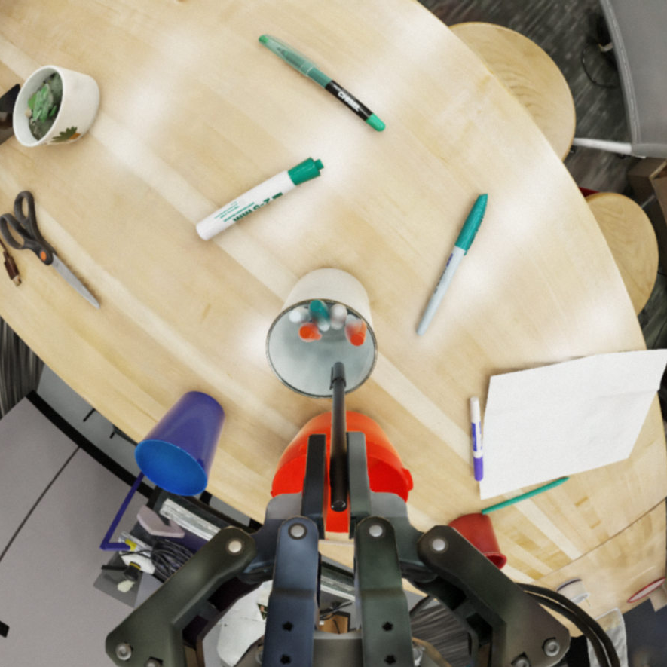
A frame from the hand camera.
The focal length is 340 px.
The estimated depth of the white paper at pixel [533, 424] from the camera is 37.0 centimetres.
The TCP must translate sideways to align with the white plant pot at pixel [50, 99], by 25.5 centimetres to the left.
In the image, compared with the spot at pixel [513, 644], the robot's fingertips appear higher.
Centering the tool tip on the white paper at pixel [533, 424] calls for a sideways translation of 24.3 centimetres to the right.
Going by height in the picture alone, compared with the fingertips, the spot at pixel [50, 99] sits higher.
